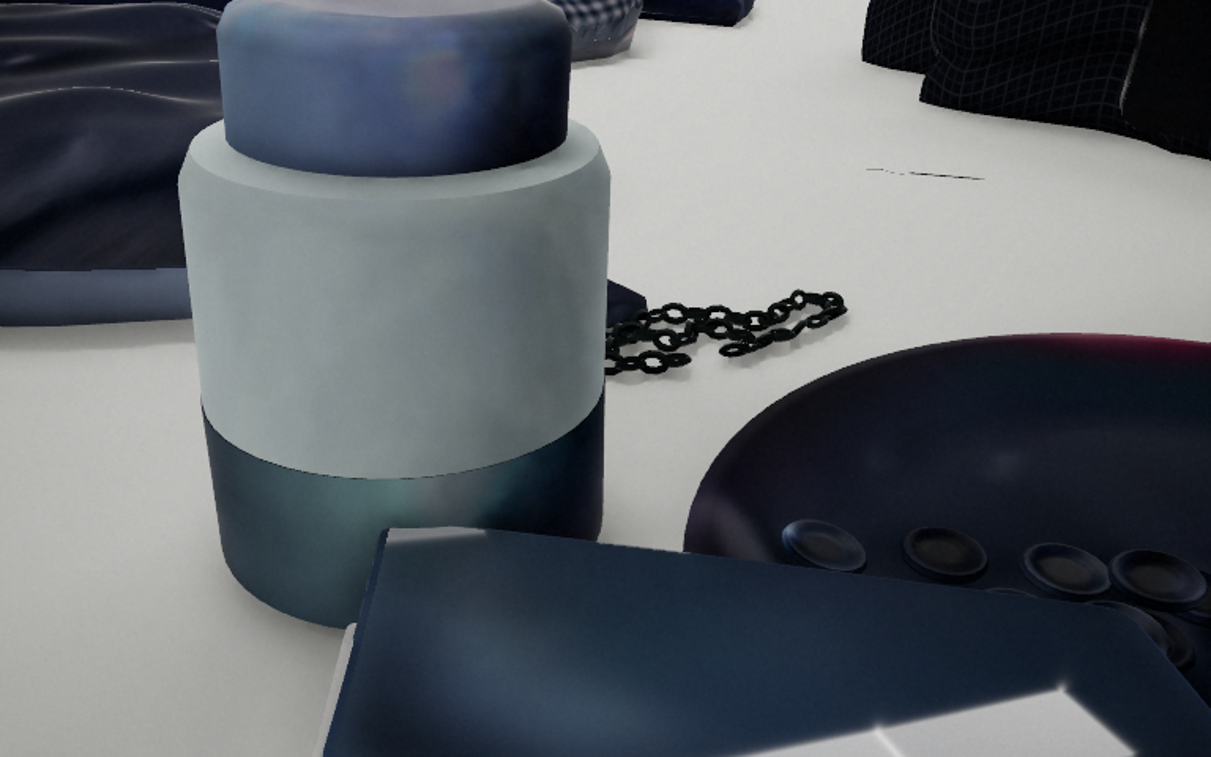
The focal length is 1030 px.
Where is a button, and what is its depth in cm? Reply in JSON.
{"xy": [967, 562], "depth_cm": 23.1}
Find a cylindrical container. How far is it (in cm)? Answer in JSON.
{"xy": [320, 281], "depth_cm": 17.4}
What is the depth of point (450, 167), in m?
0.18
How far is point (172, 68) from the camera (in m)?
0.44
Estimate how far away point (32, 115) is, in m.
0.36
